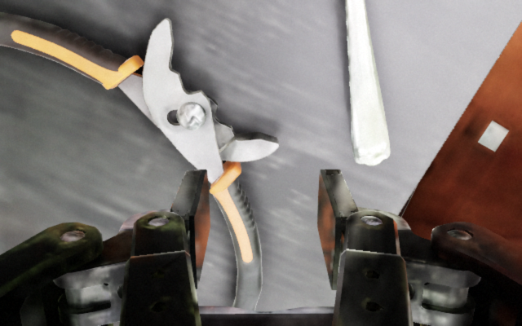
Aligning with the pliers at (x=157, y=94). Lateral correction? Vertical correction? In cm, please.
The offset is 4.6 centimetres left and 2.3 centimetres up.
Aligning with the surface at (x=20, y=58). Lateral correction? Vertical correction? In cm, please.
The offset is 10.6 centimetres left and 3.8 centimetres up.
Aligning with the surface at (x=432, y=94). Lateral correction? Vertical correction? In cm, please.
The offset is 7.9 centimetres right and 2.0 centimetres up.
Aligning with the surface at (x=120, y=12). Lateral correction? Vertical correction? In cm, please.
The offset is 6.1 centimetres left and 5.7 centimetres up.
How far apart sideways are the gripper tips and the fork, and in what direction? In cm, please.
That's 5.1 centimetres right.
